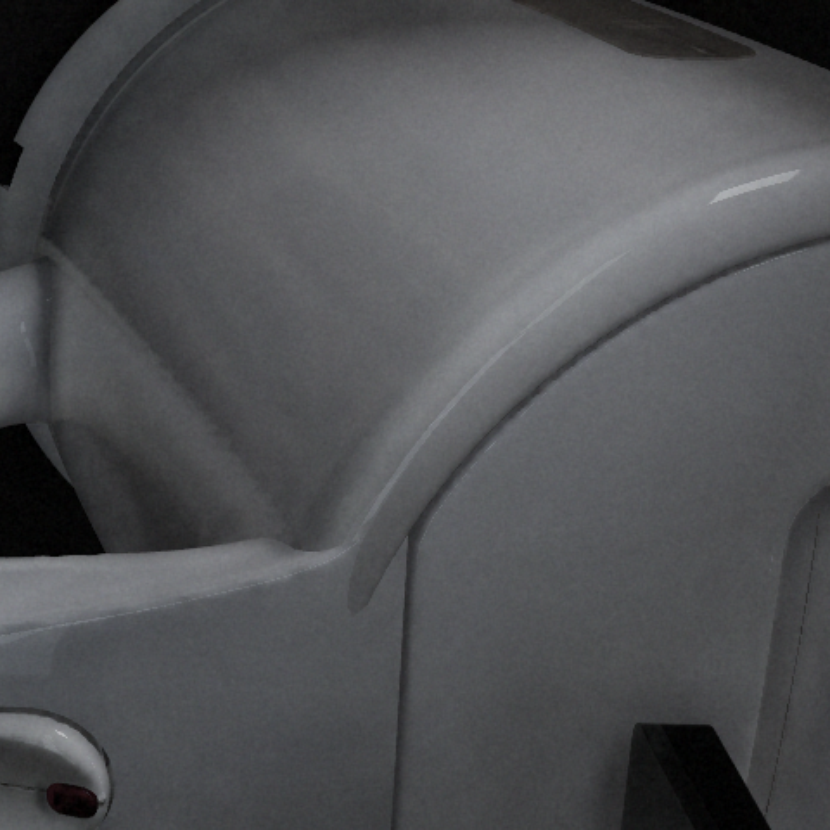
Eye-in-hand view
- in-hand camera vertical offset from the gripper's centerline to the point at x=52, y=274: Up 1.2 cm.
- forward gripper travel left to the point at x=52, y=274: 11.6 cm.
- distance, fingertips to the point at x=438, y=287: 5.2 cm.
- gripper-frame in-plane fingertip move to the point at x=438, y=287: Right 2.6 cm; up 4.4 cm.
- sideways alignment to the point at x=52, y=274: Left 2.2 cm.
